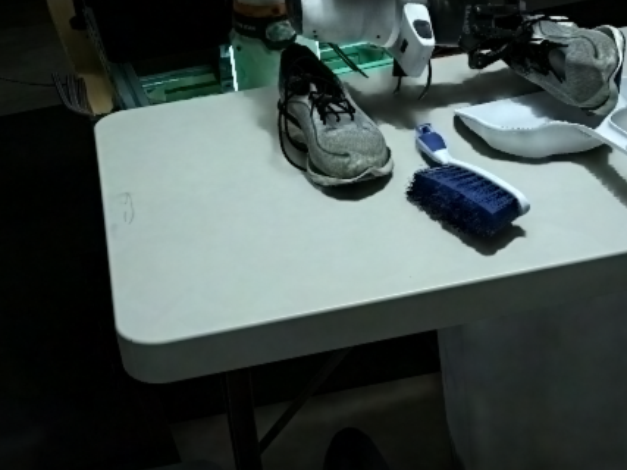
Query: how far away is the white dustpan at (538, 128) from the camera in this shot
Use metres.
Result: 1.49m
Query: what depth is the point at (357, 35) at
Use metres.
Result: 1.57m
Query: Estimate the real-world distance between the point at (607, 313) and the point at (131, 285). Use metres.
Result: 0.94m
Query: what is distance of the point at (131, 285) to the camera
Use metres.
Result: 1.36m
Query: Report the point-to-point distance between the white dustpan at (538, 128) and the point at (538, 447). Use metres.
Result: 0.81m
